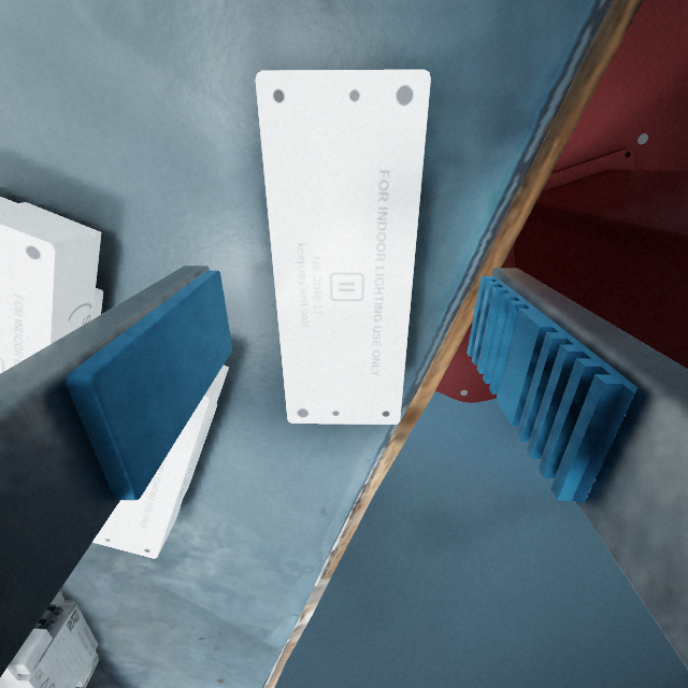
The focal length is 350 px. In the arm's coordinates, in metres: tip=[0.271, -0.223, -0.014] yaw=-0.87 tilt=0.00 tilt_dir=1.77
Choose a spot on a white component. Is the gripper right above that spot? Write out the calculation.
White component: pixel (343, 364)
Spot straight below the gripper: (349, 297)
Gap right in the picture ~ -0.002 m
Gap up in the picture ~ -0.022 m
Picture right, in the arm's axes = (cos(yaw), sin(yaw)) = (cos(-0.87), sin(-0.87)) = (0.645, -0.764)
Picture up, in the arm's axes = (-sin(yaw), cos(yaw)) = (0.764, 0.645)
Move = gap right * picture right + gap up * picture up = -0.002 * (0.645, -0.764) + (-0.022) * (0.764, 0.645) = (-0.018, -0.013) m
Goal = tip + move = (0.271, -0.223) + (-0.018, -0.013) = (0.253, -0.236) m
Distance to move = sqrt((-0.018)**2 + (-0.013)**2) = 0.022 m
Lined up (within 0.02 m)? 0.022 >= 0.02, so no
